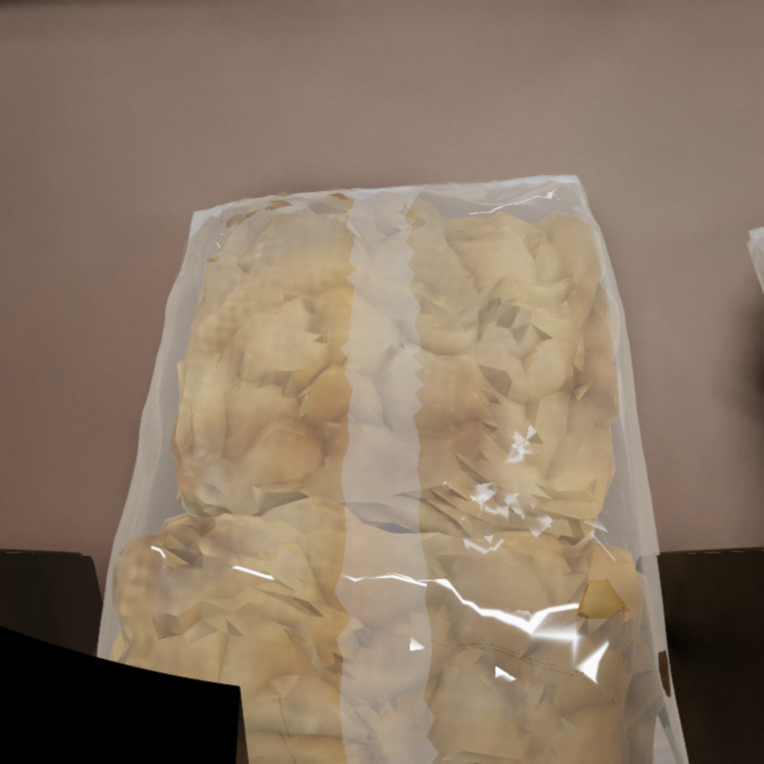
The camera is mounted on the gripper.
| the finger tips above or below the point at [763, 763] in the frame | above |
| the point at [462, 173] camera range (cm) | 16 |
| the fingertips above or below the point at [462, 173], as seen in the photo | below |
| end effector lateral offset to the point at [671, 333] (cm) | right: 5 |
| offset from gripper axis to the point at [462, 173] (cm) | right: 2, up: 4 |
